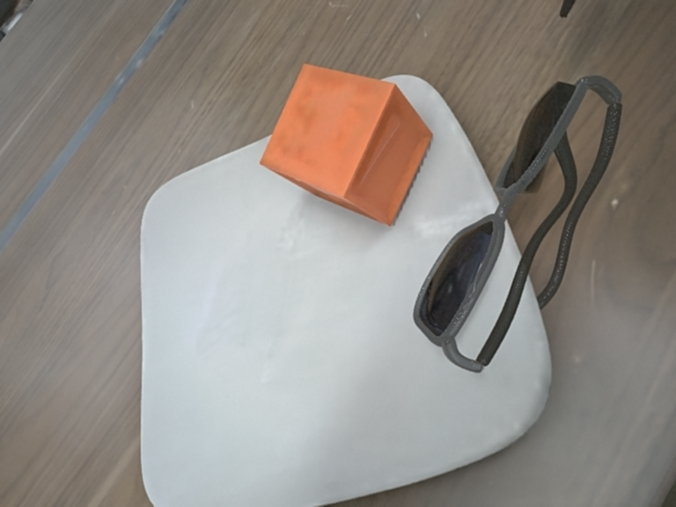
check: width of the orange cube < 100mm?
Yes

